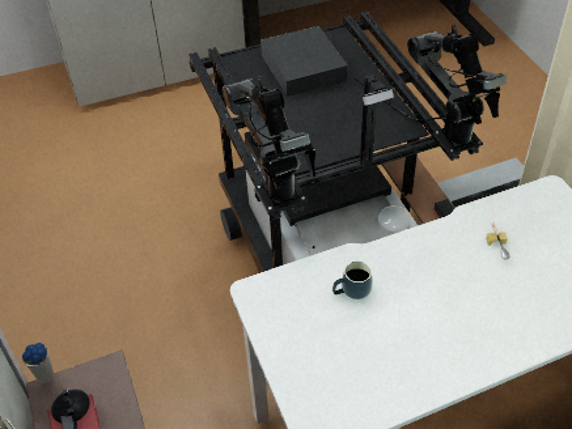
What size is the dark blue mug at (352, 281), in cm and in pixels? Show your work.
Actual size ≈ 10.9 cm
Endpoints: (352, 261), (352, 299)
Size in the image = 299 - 261 = 38 px
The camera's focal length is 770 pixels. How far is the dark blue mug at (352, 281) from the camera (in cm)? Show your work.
Distance from the camera = focal length * actual size / size in the image = 770 * 10.9 / 38 = 220.9 cm
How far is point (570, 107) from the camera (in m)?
2.700
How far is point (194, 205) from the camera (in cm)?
347.6
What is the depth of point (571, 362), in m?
2.941
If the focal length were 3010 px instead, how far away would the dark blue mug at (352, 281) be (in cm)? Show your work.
Distance from the camera = focal length * actual size / size in the image = 3010 * 10.9 / 38 = 863.4 cm
